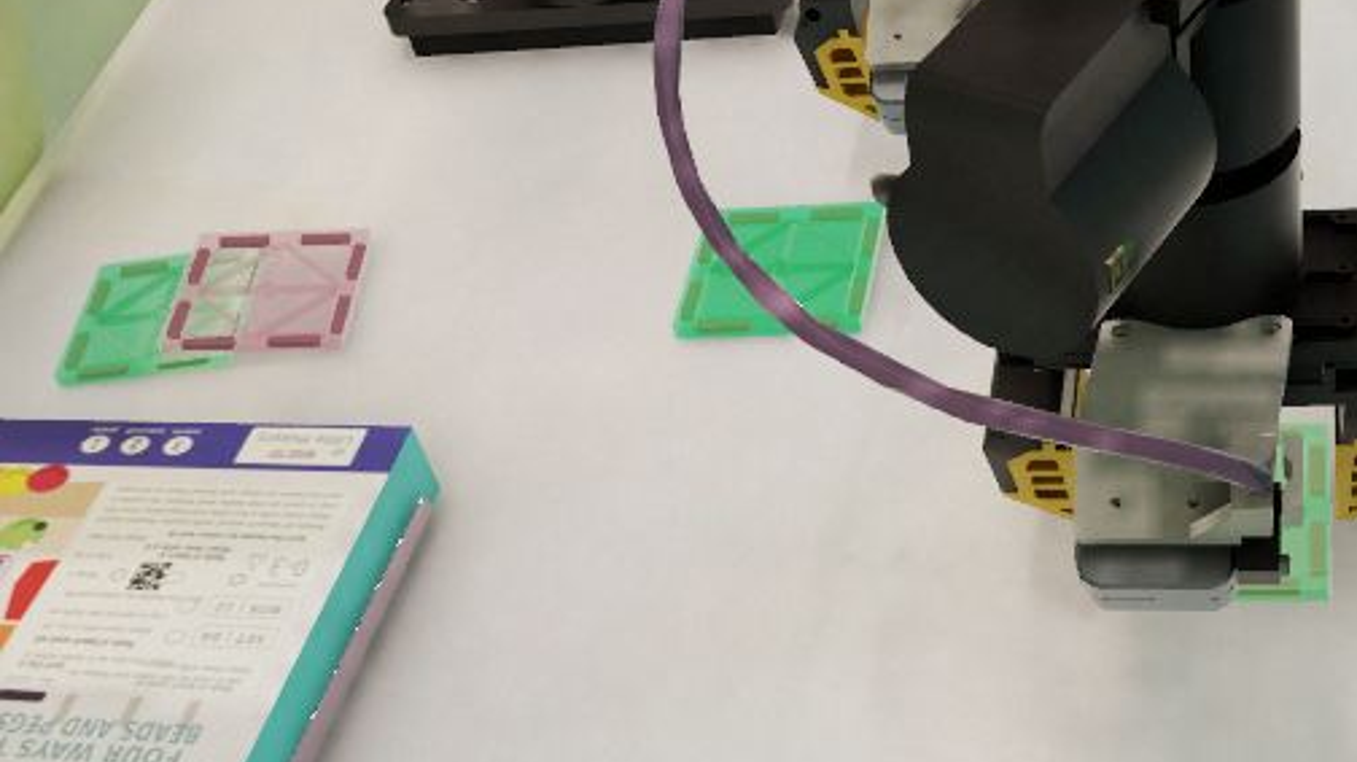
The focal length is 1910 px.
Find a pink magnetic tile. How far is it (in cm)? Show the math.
Location: (310, 310)
Opposite edges: (175, 294), (360, 289)
Size in the image = √((360 − 175)² + (294 − 289)²) = 185 px
Real size ≈ 7.7 cm
Depth = focal length × real size / size in the image = 1910 × 7.7 / 185 = 79.5 cm
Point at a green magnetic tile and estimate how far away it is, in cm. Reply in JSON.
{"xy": [109, 329], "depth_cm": 79.7}
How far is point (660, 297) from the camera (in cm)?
76.1
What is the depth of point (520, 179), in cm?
83.4
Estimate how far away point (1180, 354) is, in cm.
51.7
